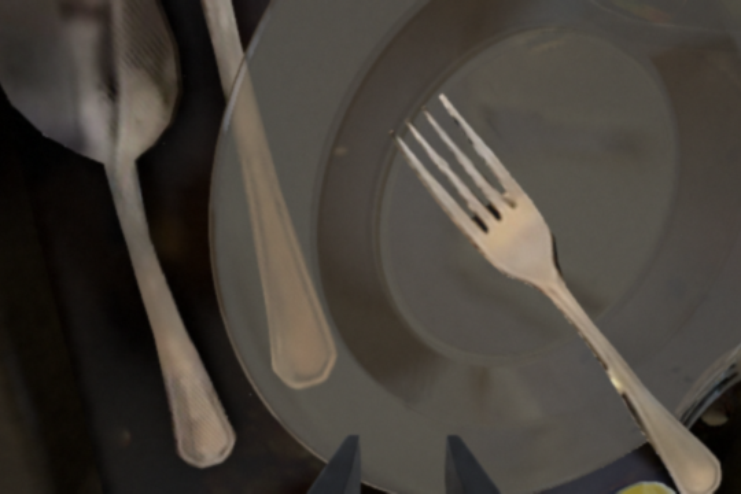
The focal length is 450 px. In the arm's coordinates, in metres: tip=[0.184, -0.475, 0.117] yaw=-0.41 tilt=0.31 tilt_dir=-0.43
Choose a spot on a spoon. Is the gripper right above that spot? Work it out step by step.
Spoon: at (56, 77)
Where the gripper would land: (369, 371)
Offset right in the picture ~ -0.069 m
Offset up in the picture ~ 0.089 m
Picture right, in the arm's axes = (cos(yaw), sin(yaw)) = (cos(-0.41), sin(-0.41)) = (0.917, -0.399)
Picture up, in the arm's axes = (-sin(yaw), cos(yaw)) = (0.399, 0.917)
Move = offset right * picture right + offset up * picture up = -0.069 * (0.917, -0.399) + 0.089 * (0.399, 0.917) = (-0.028, 0.109) m
Goal = tip + move = (0.184, -0.475) + (-0.028, 0.109) = (0.156, -0.366) m
Length of the move = sqrt((-0.028)**2 + 0.109**2) = 0.113 m
Lined up (within 0.02 m)? 0.113 >= 0.02, so no
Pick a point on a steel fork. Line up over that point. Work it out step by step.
Steel fork: at (533, 258)
Where the gripper would land: (369, 371)
Offset right in the picture ~ 0.059 m
Offset up in the picture ~ 0.031 m
Picture right, in the arm's axes = (cos(yaw), sin(yaw)) = (cos(-0.41), sin(-0.41)) = (0.917, -0.399)
Picture up, in the arm's axes = (-sin(yaw), cos(yaw)) = (0.399, 0.917)
Move = offset right * picture right + offset up * picture up = 0.059 * (0.917, -0.399) + 0.031 * (0.399, 0.917) = (0.066, 0.005) m
Goal = tip + move = (0.184, -0.475) + (0.066, 0.005) = (0.250, -0.470) m
Length of the move = sqrt(0.066**2 + 0.005**2) = 0.066 m
Lined up before moving (within 0.02 m)? 0.066 >= 0.02, so no
